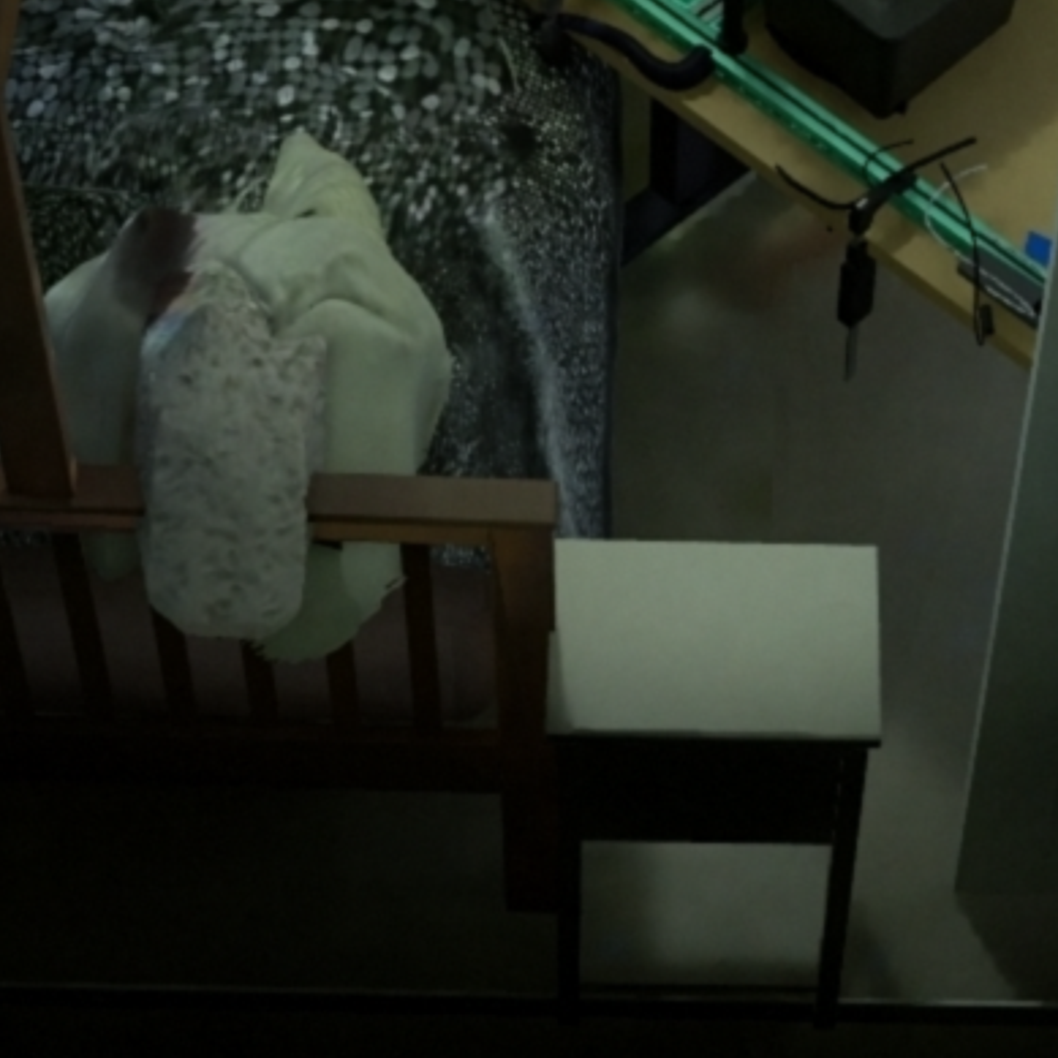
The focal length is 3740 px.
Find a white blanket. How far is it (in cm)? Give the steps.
Position in the image: (289, 365)
Edge pixels: (147, 210), (358, 625)
Size in pixels = sqrt((358 - 147)^2 + (625 - 210)^2) = 466 px
True size ≈ 56.3 cm
Depth = focal length * true size / size in pixels = 3740 * 56.3 / 466 = 451.8 cm
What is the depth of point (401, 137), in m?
4.805
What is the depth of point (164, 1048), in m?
4.860
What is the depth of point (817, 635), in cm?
447.0
